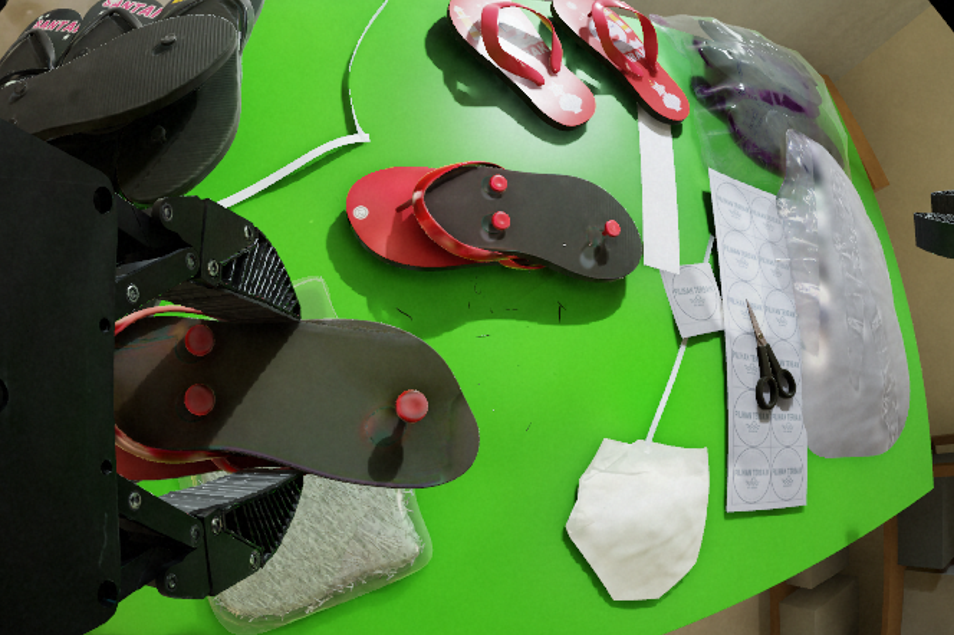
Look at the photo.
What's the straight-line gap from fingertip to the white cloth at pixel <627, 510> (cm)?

23.9 cm

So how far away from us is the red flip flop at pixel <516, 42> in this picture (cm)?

36.2 cm

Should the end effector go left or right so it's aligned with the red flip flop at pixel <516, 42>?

right

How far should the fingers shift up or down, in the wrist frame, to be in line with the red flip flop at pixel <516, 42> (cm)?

30.1 cm up

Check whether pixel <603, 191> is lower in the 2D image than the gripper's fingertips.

no

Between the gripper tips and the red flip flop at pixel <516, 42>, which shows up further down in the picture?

the gripper tips

